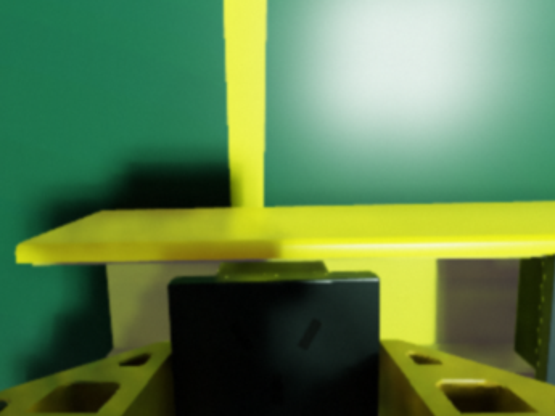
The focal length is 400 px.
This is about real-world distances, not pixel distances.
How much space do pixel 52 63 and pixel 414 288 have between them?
0.153 meters

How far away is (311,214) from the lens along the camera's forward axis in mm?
128

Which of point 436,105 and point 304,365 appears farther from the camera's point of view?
point 436,105

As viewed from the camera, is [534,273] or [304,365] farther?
[534,273]

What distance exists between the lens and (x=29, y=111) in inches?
5.56

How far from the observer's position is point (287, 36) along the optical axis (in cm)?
13.5

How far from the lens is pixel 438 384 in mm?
69

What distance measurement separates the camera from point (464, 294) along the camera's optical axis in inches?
5.82

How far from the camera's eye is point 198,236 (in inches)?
4.02

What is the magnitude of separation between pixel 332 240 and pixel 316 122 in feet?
0.188

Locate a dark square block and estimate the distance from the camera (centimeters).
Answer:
(308, 413), 8.5 centimeters

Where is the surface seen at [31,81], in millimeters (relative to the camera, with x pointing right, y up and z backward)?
(-88, 45, -139)

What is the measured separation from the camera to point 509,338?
15.0 centimetres

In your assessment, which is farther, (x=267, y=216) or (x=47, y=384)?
(x=267, y=216)

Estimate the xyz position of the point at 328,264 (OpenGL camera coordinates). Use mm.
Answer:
(19, -21, -147)

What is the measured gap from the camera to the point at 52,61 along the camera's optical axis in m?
0.138

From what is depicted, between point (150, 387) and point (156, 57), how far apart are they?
0.357 feet

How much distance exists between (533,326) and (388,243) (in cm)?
6.2
